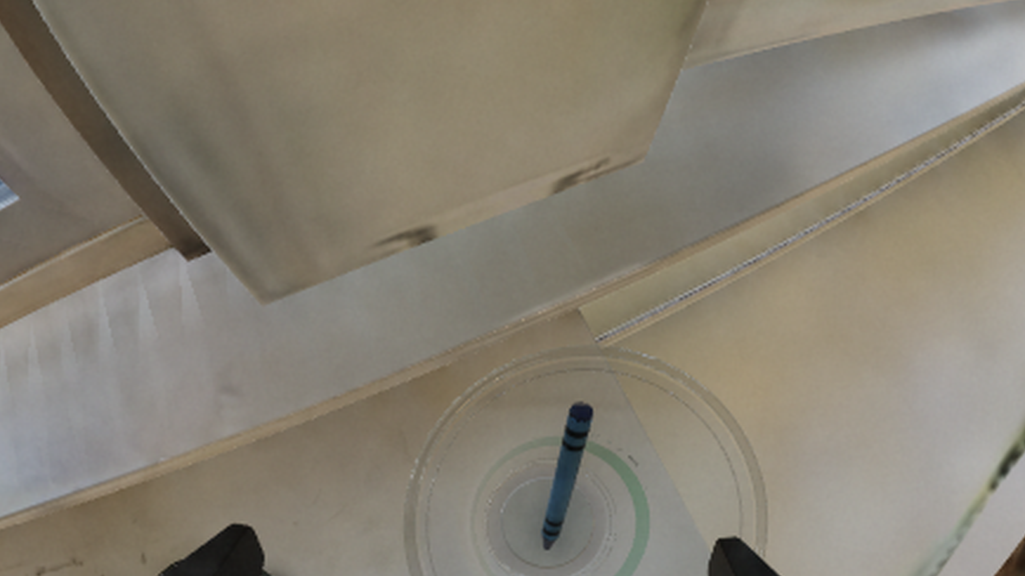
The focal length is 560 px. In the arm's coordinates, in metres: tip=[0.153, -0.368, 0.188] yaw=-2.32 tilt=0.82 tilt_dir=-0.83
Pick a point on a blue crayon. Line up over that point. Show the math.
Blue crayon: pixel (572, 454)
Spot straight below the gripper: (481, 540)
Error right in the picture ≈ 0.030 m
Error up in the picture ≈ 0.031 m
Picture right, in the arm's axes = (cos(yaw), sin(yaw)) = (cos(-2.32), sin(-2.32)) = (-0.681, -0.732)
Picture up, in the arm's axes = (-sin(yaw), cos(yaw)) = (0.732, -0.681)
Move = error right × picture right + error up × picture up = 0.030 × (-0.681, -0.732) + 0.031 × (0.732, -0.681) = (0.002, -0.043) m
Goal = tip + move = (0.153, -0.368) + (0.002, -0.043) = (0.155, -0.411) m
Length of the move = √(0.002² + (-0.043)²) = 0.043 m
Already lined up (within 0.02 m)? 0.043 ≥ 0.02, so no
